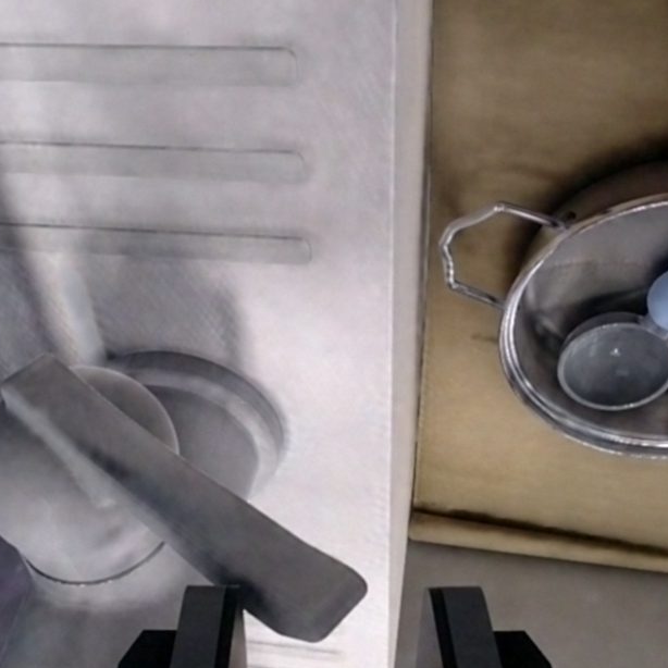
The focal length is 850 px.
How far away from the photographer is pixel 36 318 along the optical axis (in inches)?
7.43

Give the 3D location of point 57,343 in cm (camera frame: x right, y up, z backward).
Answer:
(-6.3, -0.2, -19.3)

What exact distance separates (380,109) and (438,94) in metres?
0.106

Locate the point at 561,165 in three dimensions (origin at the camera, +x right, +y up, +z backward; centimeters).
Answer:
(6.5, 4.8, -25.2)

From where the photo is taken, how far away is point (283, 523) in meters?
0.228

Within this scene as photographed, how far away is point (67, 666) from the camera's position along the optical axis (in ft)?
0.470

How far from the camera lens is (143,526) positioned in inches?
5.62

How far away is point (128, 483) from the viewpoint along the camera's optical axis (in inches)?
4.77

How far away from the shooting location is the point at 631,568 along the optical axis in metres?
0.355

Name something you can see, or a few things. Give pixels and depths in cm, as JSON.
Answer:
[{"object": "tap lever", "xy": [86, 460], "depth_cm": 12.6}]

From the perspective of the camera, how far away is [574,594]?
1.137 ft

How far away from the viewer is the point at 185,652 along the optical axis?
9.4cm

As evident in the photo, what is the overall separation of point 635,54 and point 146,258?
0.139m
